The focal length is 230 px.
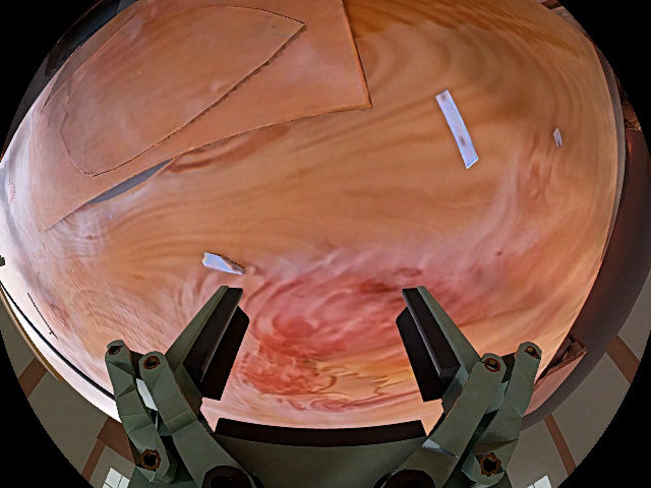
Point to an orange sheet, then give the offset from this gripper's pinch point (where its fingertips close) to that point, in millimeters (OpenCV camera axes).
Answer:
(302, 69), offset (-13, -137, -4)

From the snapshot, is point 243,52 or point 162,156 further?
point 162,156

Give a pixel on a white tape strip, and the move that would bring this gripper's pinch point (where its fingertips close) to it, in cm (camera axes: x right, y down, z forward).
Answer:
(445, 99), offset (8.2, -12.3, -0.2)

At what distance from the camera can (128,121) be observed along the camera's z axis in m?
0.125

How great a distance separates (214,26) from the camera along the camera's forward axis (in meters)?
0.102

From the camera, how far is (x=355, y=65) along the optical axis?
0.116 m

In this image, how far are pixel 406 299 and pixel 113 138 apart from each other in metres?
0.255

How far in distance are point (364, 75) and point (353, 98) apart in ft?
0.059

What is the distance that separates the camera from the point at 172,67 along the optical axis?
11.2cm

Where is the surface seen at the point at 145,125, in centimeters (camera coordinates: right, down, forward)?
(-14.2, -9.3, 12.7)

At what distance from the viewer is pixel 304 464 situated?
3.4 centimetres

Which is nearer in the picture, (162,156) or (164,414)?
(164,414)

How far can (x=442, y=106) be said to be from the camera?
0.122 m

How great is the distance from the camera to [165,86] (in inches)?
4.62

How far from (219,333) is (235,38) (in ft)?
0.594

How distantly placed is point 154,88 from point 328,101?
14.0cm

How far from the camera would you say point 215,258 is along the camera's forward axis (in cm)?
16.4

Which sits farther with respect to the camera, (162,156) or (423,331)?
(162,156)

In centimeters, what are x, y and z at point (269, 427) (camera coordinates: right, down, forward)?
(-1.4, 4.5, 4.3)
